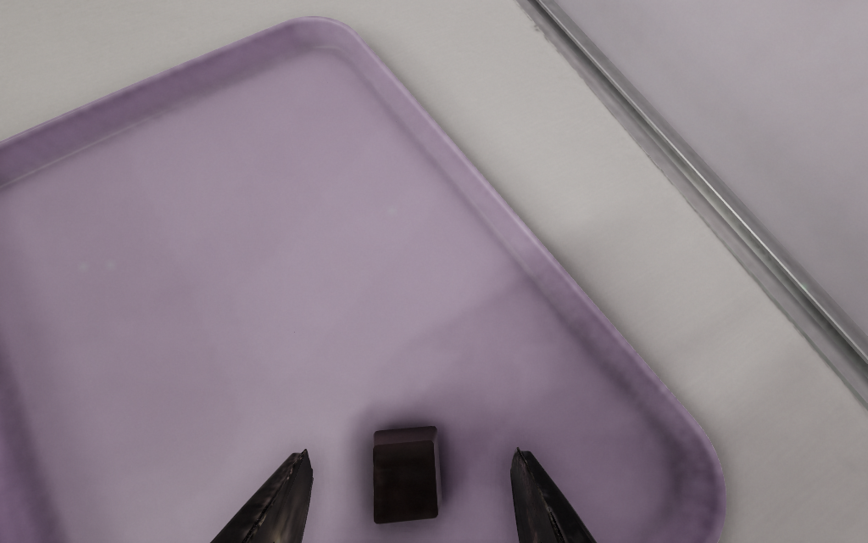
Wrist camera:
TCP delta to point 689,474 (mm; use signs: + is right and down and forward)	(107, 24, 12)
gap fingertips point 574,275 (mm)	109
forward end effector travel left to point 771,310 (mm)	64
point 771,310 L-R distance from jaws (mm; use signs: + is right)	170
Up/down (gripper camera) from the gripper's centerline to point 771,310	up
